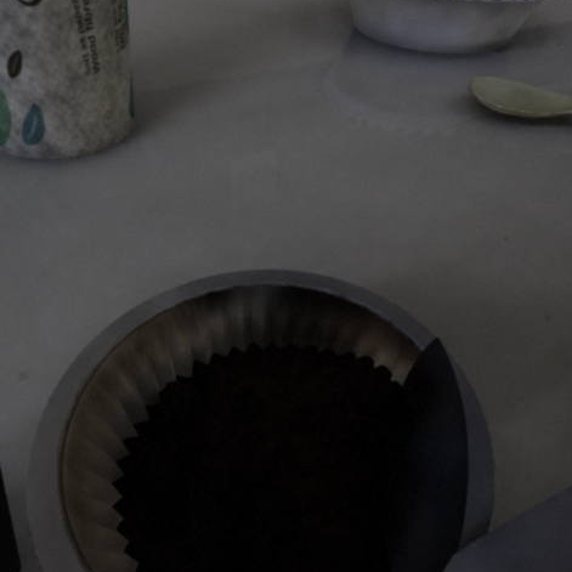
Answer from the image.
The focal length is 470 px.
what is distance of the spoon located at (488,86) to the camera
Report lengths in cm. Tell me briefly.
Looks like 24.3 cm.
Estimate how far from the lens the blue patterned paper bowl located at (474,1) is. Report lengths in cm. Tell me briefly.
I'd say 26.7 cm.
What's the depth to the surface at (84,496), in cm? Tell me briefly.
About 4.8 cm from the camera.
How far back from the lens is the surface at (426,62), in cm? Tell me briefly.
It's about 28.6 cm away.
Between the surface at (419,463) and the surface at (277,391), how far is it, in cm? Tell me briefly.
Approximately 2.2 cm.
